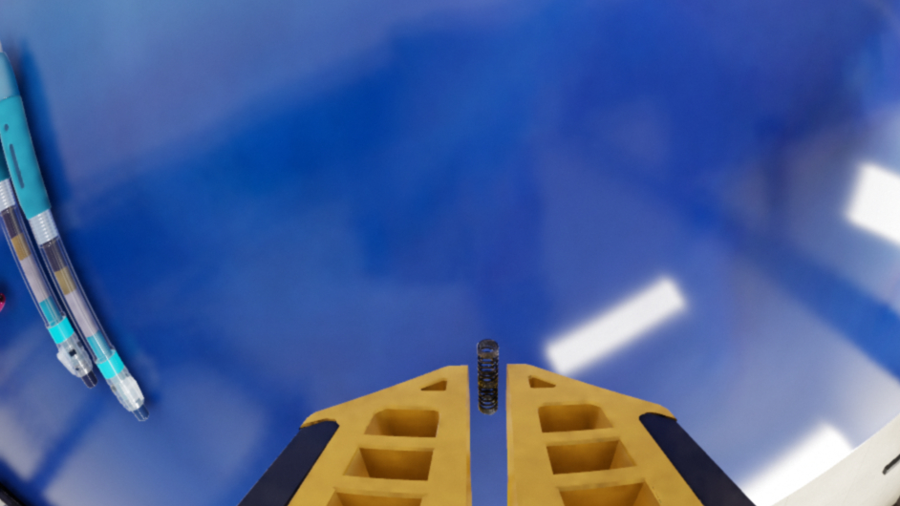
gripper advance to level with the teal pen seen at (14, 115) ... 1.8 centimetres.
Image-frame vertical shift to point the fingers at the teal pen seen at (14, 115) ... Up.
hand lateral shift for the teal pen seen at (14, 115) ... Left: 14.8 centimetres.
